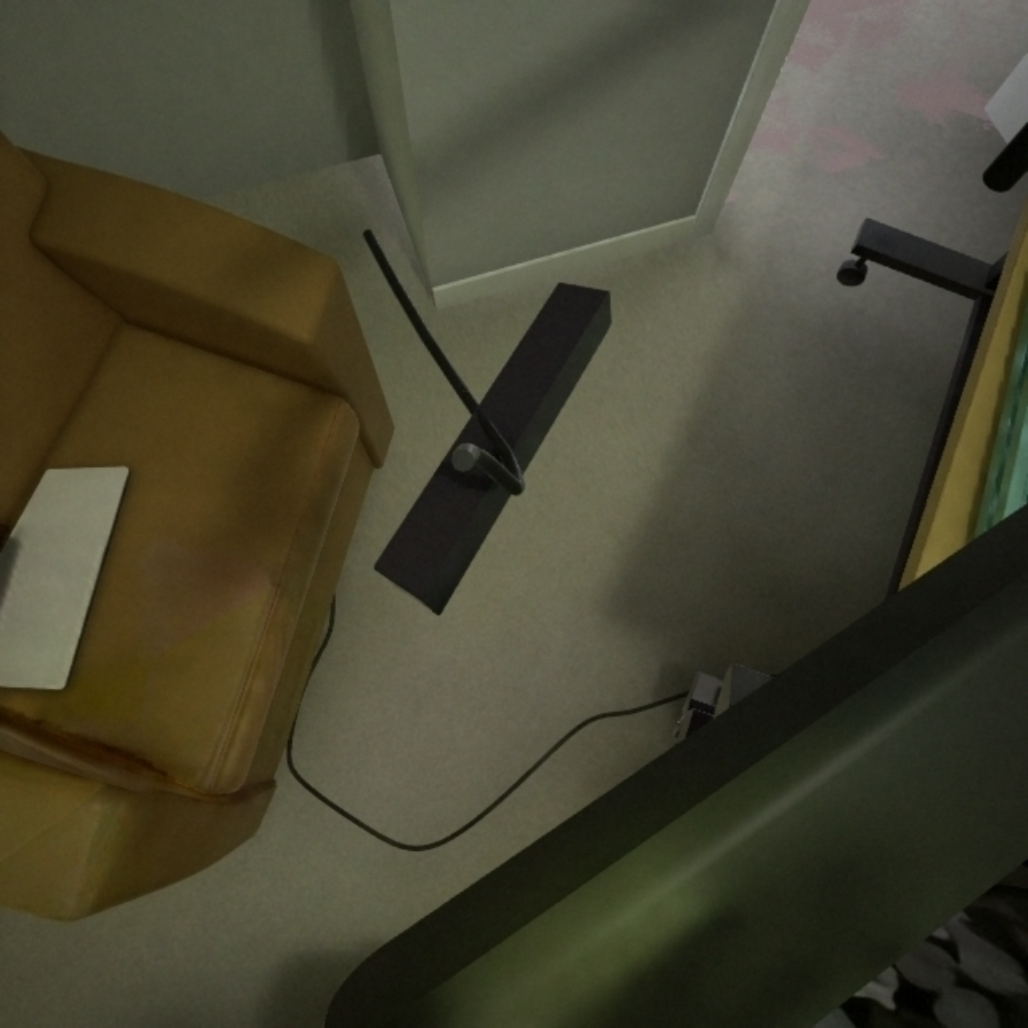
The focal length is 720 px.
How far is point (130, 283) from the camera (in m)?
0.92
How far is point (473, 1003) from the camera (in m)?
0.10
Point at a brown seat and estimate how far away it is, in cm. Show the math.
Location: (177, 423)
Edges: (92, 748), (227, 358)
Apparent span = √((227 − 92)² + (748 − 358)²) = 413 px
True span ≈ 56.8 cm
Depth = focal length × true span / apparent span = 720 × 56.8 / 413 = 99.0 cm
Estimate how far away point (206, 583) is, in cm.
98.1
